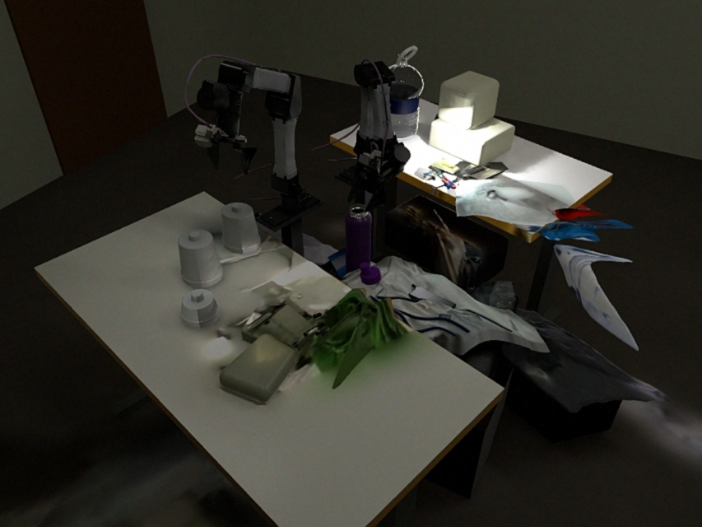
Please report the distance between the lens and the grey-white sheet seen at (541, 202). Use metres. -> 2.05
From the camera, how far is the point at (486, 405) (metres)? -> 1.45
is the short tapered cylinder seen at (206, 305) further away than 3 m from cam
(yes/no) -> no
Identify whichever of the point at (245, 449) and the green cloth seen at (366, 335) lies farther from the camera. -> green cloth seen at (366, 335)
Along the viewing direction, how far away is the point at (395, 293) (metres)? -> 1.84
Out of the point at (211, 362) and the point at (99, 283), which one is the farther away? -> point at (99, 283)
